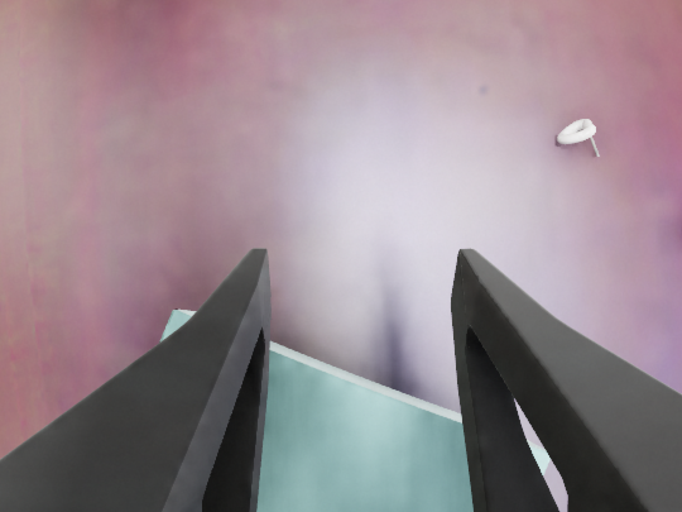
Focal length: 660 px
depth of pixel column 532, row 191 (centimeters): 19
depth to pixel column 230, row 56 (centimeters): 19
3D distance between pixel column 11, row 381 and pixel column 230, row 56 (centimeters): 12
